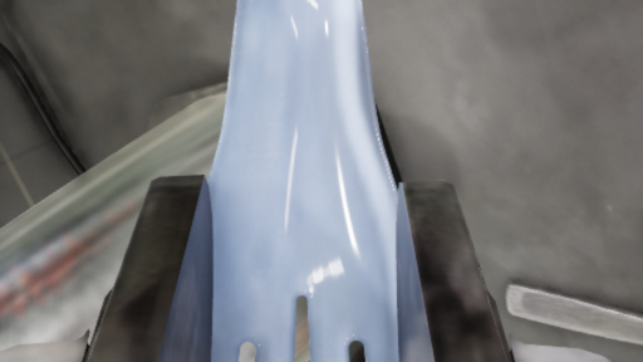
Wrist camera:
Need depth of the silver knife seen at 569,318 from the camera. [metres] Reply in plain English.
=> Maybe 0.345 m.
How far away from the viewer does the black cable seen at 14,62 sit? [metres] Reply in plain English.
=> Around 0.497 m.
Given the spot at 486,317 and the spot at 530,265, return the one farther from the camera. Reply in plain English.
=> The spot at 530,265 is the farther one.
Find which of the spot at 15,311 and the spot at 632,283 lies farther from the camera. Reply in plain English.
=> The more distant is the spot at 632,283.
